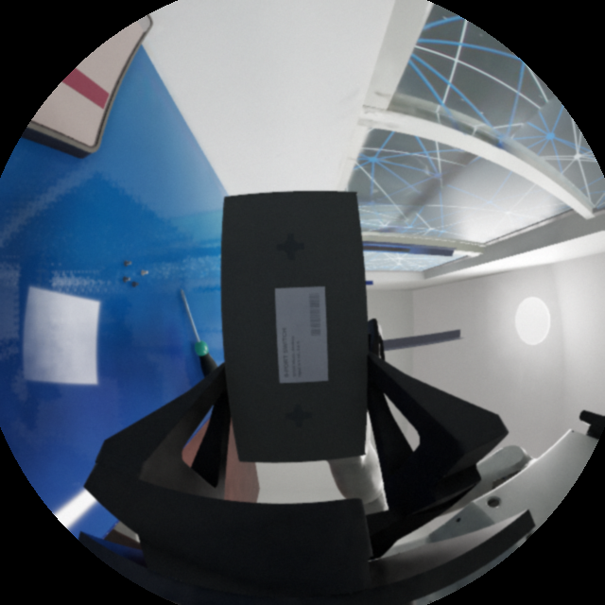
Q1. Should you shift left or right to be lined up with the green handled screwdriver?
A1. Horizontally, the green handled screwdriver is offset from the gripper to the left.

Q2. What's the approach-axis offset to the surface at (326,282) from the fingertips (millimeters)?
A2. The fingertips would draw level with the surface at (326,282) after a forward move of 11 mm.

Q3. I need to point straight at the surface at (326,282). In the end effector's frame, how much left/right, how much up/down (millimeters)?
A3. To center the surface at (326,282) on the tool axis, the gripper moves 15 mm to the right and 42 mm up.

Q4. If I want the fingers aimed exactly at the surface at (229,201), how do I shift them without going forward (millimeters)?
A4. The in-plane displacement between the gripper axis and the surface at (229,201) amounts to 33 mm to the left and 80 mm up.

